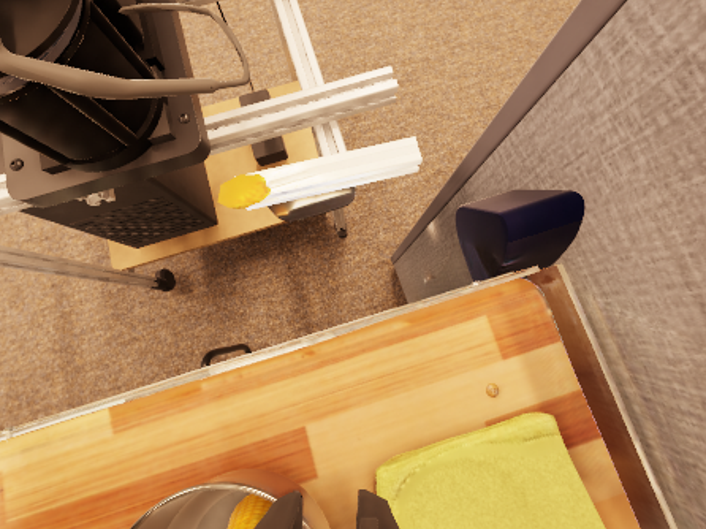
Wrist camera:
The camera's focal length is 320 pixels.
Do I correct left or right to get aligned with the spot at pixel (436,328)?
right
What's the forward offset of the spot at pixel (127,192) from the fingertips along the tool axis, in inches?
approx. 9.6 in
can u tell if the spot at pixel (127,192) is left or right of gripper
left
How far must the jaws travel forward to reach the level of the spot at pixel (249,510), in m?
approx. 0.045 m
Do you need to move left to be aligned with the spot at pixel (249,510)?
yep
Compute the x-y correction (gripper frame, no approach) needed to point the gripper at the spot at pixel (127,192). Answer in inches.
left: 11.2 in, up: 9.2 in
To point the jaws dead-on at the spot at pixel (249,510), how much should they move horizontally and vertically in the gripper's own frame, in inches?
left: 1.9 in, down: 0.9 in
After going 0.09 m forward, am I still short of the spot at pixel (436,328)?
nope
